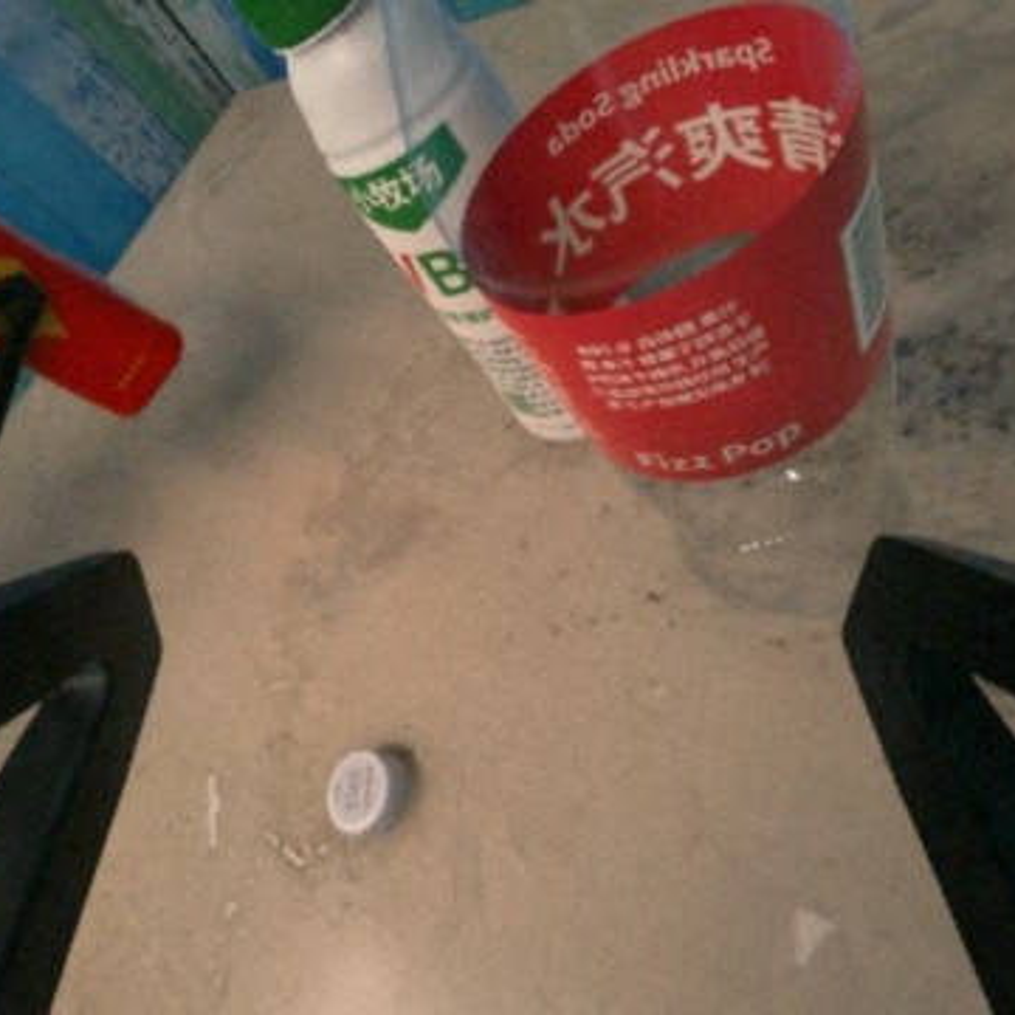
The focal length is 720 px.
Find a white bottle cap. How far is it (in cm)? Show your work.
Location: (367, 779)
Opposite edges: (327, 793), (410, 793)
Size in the image = 410 - 327 = 83 px
Physical size ≈ 3.2 cm
Distance from the camera = focal length × physical size / size in the image = 720 × 3.2 / 83 = 27.8 cm
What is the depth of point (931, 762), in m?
0.066
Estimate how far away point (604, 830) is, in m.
0.230
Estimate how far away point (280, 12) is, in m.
0.175
